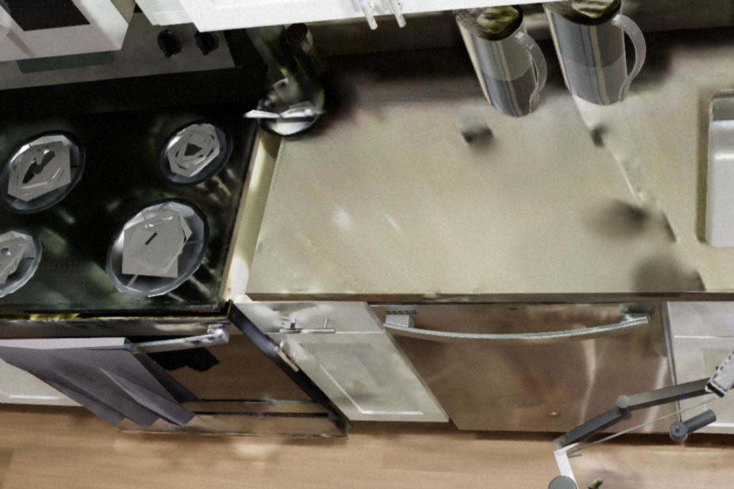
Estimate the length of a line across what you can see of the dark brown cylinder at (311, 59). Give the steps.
True span ≈ 16.0 cm
Edge pixels: (291, 24), (325, 83)
Span in pixels = √((325 − 291)² + (83 − 24)²) = 68 px
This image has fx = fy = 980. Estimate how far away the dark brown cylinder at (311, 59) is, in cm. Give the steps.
Depth = focal length × true span ÷ span in pixels = 980 × 16.0 ÷ 68 = 230.6 cm
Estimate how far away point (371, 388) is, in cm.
257.3
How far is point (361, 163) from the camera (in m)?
2.18
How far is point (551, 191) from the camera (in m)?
2.02
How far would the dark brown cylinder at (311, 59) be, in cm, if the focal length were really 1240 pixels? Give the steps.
Depth = focal length × true span ÷ span in pixels = 1240 × 16.0 ÷ 68 = 291.8 cm
